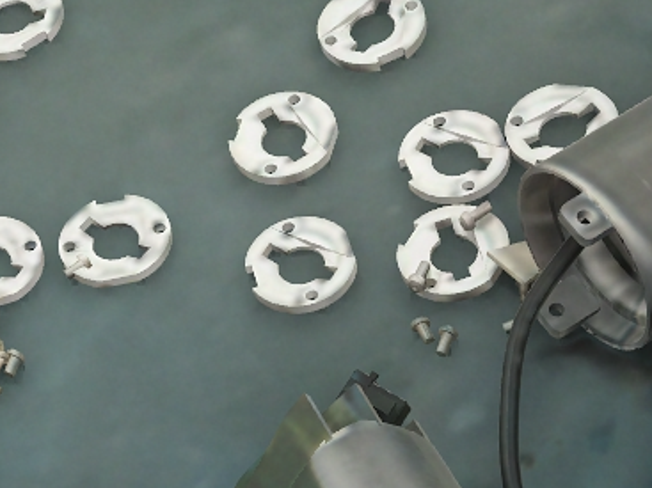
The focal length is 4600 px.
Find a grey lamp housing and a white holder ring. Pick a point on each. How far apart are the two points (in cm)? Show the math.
Grey lamp housing: pixel (349, 487), depth ≈ 91.8 cm
White holder ring: pixel (416, 265), depth ≈ 100.6 cm
Gap in the image plane ≈ 4.6 cm
Depth gap = 100.6 - 91.8 = 8.8 cm
Straight-line distance = √(gap in the image plane² + depth gap²) = √(4.6² + 8.8²) = 9.9 cm
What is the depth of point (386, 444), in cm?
92.7
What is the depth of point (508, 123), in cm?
102.7
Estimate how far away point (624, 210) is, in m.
0.952
